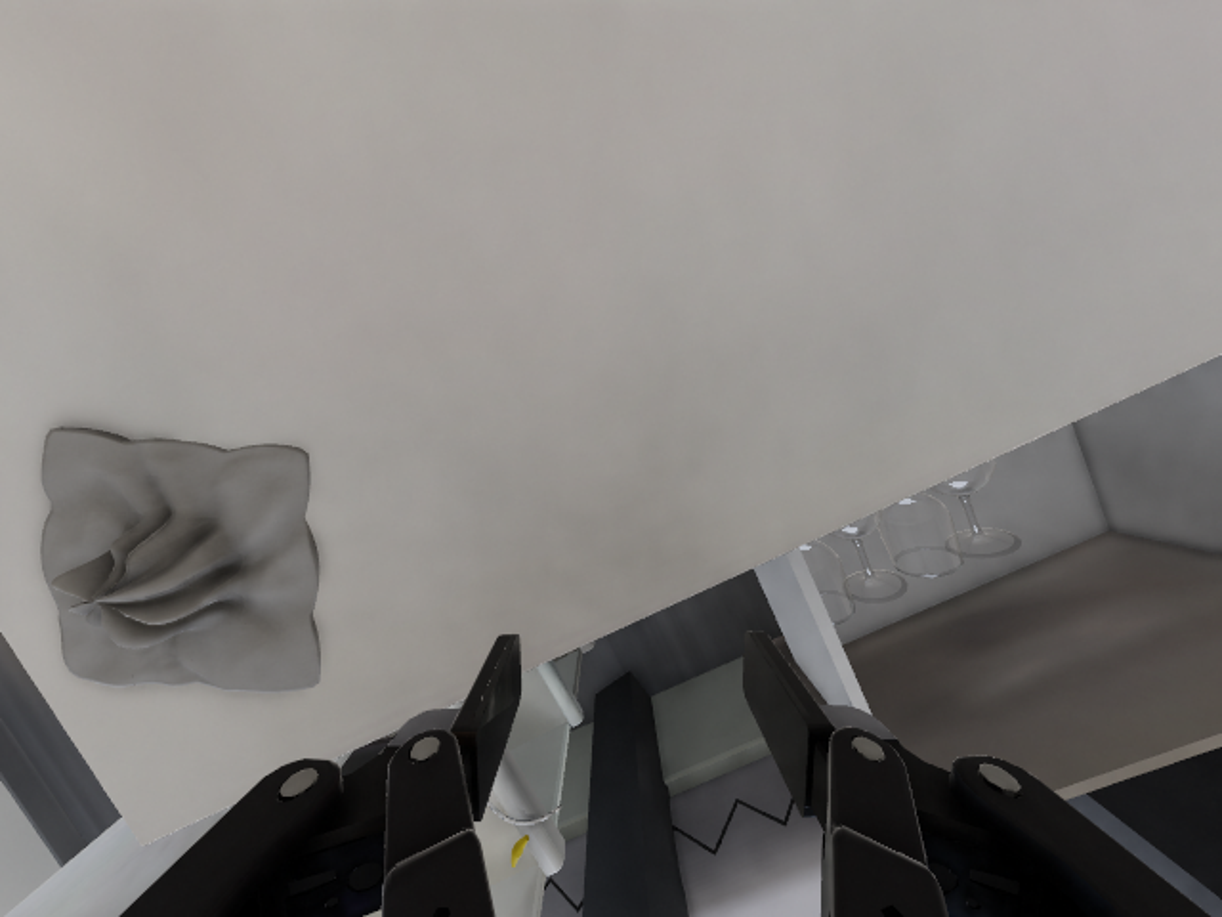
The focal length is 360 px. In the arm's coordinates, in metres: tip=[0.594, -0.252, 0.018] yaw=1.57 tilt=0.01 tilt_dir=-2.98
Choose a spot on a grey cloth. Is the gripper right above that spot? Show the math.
Grey cloth: pixel (136, 537)
Going straight down, the gripper lands at: (623, 564)
Gap right in the image ≈ -0.228 m
Gap up in the image ≈ 0.021 m
Image right, in the arm's axes = (cos(yaw), sin(yaw)) = (cos(1.57), sin(1.57)) = (0.001, 1.000)
Image up, in the arm's axes = (-sin(yaw), cos(yaw)) = (-1.000, 0.001)
Move = gap right × image right + gap up × image up = -0.228 × (0.001, 1.000) + 0.021 × (-1.000, 0.001) = (-0.021, -0.228) m
Target = tip + move = (0.594, -0.252) + (-0.021, -0.228) = (0.573, -0.480) m
Distance to move = √((-0.021)² + (-0.228)²) = 0.229 m
Lined up (within 0.02 m)? 0.229 ≥ 0.02, so no
